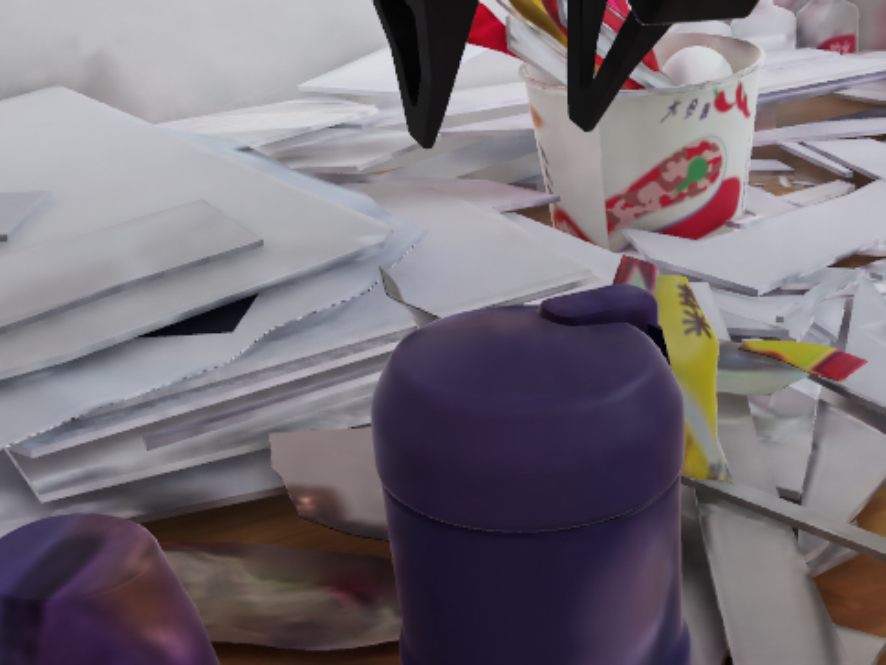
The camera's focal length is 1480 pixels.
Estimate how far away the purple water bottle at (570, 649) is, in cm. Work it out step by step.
Actual size ≈ 7.3 cm
Edge pixels: (401, 661), (691, 642)
Size in pixels = √((691 - 401)² + (661 - 642)²) = 291 px
Depth = focal length × actual size / size in pixels = 1480 × 7.3 / 291 = 37.1 cm
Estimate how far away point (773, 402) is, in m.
0.558
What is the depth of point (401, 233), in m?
0.618
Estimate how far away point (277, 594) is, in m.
0.471
